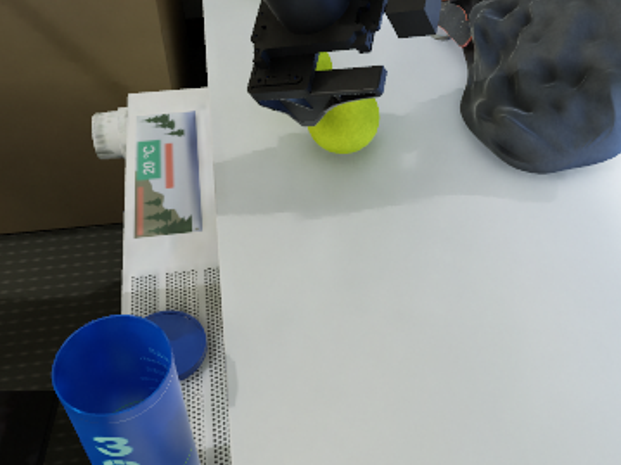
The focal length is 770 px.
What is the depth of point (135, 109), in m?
0.990
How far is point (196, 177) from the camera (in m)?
0.910
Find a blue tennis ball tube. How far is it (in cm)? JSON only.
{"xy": [97, 369], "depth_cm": 55.0}
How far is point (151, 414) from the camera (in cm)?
49.1
